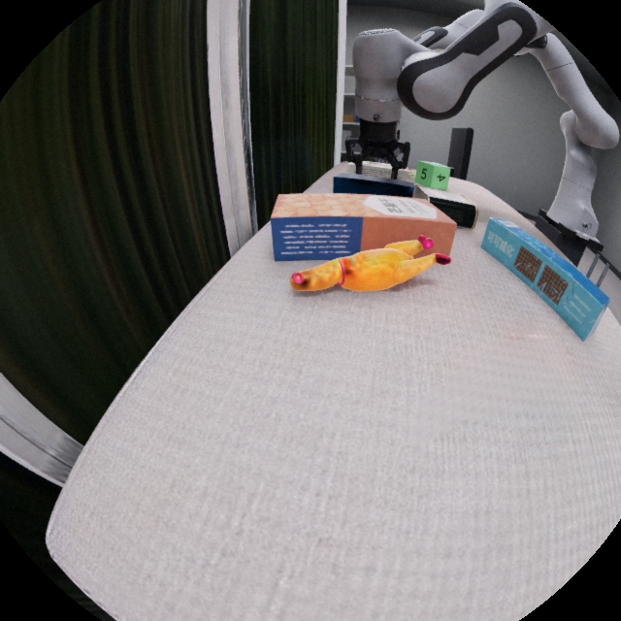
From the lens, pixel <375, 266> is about 21.3 cm away.
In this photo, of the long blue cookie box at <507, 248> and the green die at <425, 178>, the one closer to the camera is the long blue cookie box.
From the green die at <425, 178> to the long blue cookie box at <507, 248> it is 43.6 cm.
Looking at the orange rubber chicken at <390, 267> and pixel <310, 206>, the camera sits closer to the orange rubber chicken at <390, 267>.
